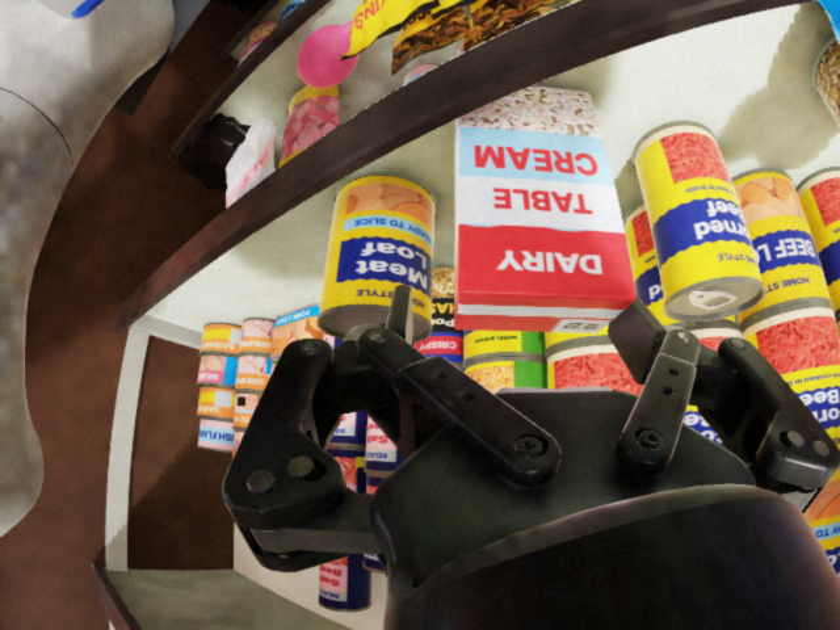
| the surface at (584, 139) depth along approach from fingertips | 0.8 in |
| the surface at (584, 139) left-right relation to gripper | right |
| depth to the surface at (316, 198) | 10.5 in |
